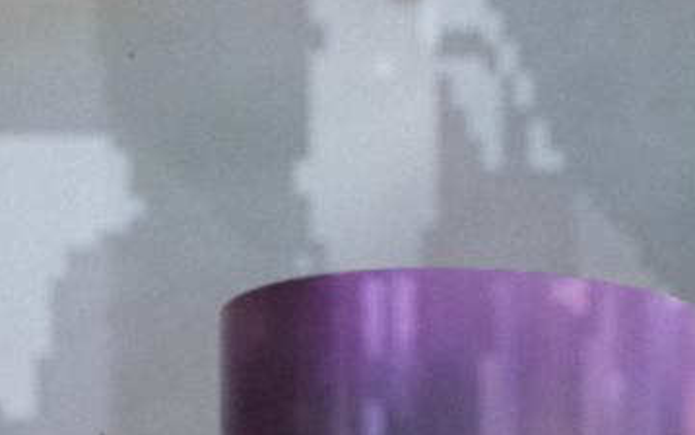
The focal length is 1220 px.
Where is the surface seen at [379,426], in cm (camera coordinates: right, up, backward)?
(0.4, -2.6, -15.0)

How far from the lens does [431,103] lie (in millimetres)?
318

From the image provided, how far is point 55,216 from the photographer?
0.317 metres

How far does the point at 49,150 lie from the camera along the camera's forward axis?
0.324 m

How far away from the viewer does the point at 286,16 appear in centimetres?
33.2

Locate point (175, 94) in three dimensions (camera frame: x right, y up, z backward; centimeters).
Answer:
(-4.5, 3.2, -32.6)

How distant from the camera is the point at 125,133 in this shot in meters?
0.324

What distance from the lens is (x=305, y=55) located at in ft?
1.072

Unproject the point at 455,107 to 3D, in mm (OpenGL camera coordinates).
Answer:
(28, 28, -317)

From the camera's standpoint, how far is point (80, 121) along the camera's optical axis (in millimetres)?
326

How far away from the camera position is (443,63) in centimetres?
32.2

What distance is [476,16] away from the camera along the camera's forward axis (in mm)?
326

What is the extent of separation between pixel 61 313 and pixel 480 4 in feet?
0.441
